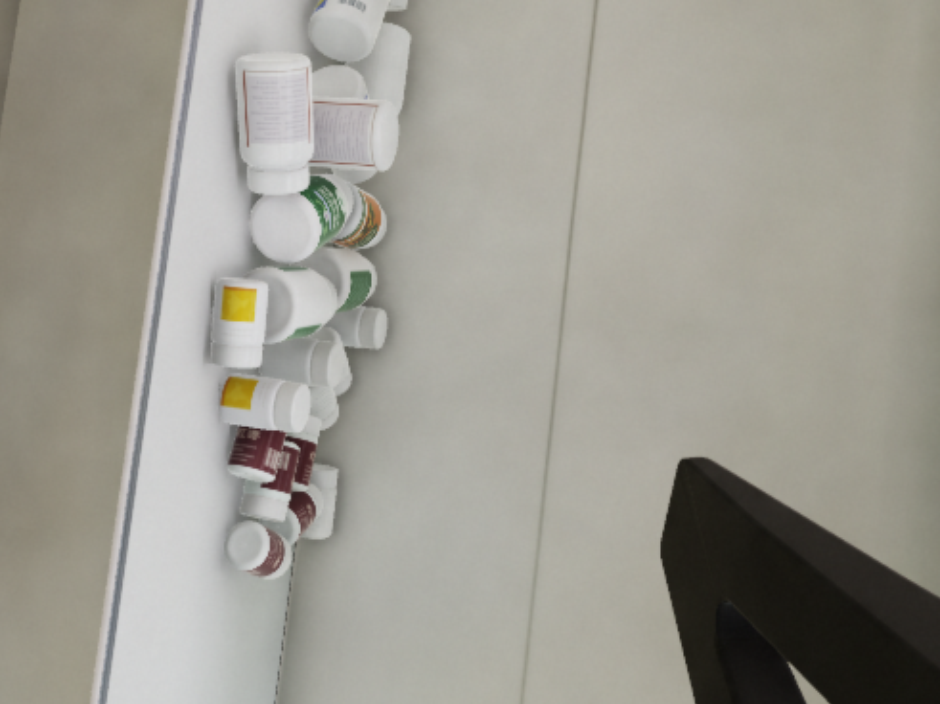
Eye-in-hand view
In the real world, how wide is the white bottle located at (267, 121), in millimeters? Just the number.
46

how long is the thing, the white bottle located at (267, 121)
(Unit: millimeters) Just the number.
75

